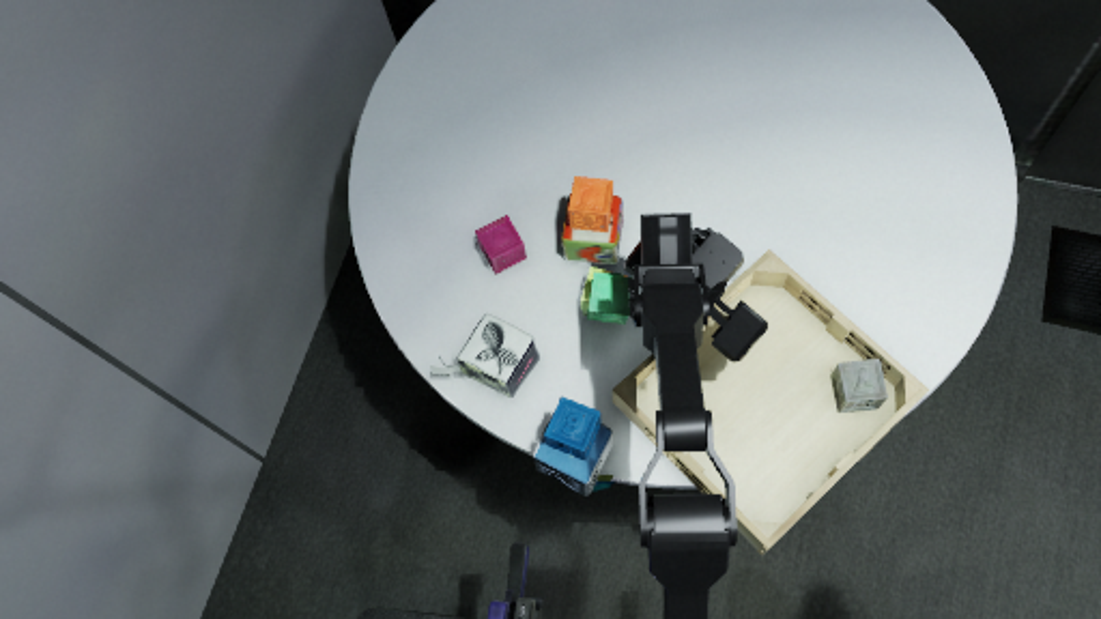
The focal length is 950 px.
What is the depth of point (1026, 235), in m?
2.170
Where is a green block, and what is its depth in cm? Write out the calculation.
Location: (609, 295)
Edge pixels: (607, 321), (613, 275)
Size in the image = sqrt((613 - 607)^2 + (321 - 275)^2) = 46 px
True size ≈ 6.6 cm
Distance from the camera = focal length * true size / size in the image = 950 * 6.6 / 46 = 136.3 cm
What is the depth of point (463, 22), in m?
1.584
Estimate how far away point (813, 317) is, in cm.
133.5
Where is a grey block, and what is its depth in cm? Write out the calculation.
Location: (848, 379)
Edge pixels: (832, 388), (885, 383)
Size in the image = sqrt((885 - 832)^2 + (388 - 383)^2) = 53 px
True size ≈ 6.9 cm
Distance from the camera = focal length * true size / size in the image = 950 * 6.9 / 53 = 123.7 cm
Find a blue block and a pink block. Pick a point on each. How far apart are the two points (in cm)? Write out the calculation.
Blue block: pixel (566, 430), depth ≈ 116.5 cm
Pink block: pixel (508, 241), depth ≈ 136.5 cm
Offset in the image plane ≈ 25.8 cm
Depth offset = 136.5 - 116.5 = 20.0 cm
Total distance = sqrt(offset in the image plane^2 + depth offset^2) = sqrt(25.8^2 + 20.0^2) = 32.6 cm
